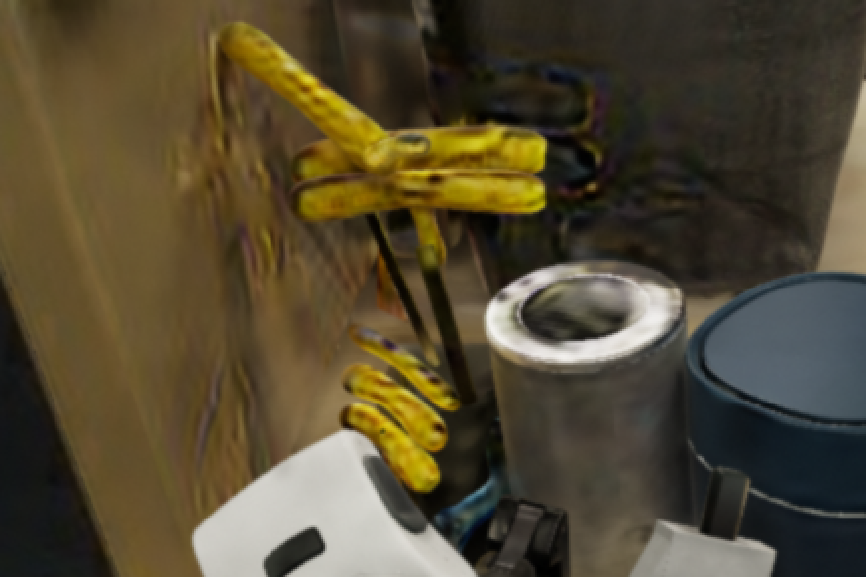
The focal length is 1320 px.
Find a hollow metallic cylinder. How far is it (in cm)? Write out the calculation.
Position in the image: (559, 332)
Edges: (484, 316), (685, 316)
Span in the image = 685 - 484 = 201 px
Physical span ~ 9.5 cm
Distance = focal length * physical span / span in the image = 1320 * 9.5 / 201 = 62.4 cm
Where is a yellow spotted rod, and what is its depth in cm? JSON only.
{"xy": [320, 205], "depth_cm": 66.5}
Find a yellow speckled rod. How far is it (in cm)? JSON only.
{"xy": [363, 133], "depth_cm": 65.1}
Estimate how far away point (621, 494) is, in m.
0.610
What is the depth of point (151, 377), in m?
0.607
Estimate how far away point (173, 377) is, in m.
0.630
